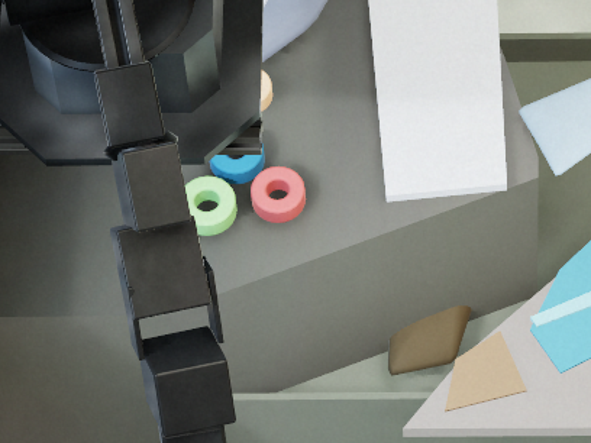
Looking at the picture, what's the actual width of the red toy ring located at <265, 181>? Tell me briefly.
Looks like 0.04 m.

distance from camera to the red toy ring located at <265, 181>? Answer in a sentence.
The depth is 2.45 m.

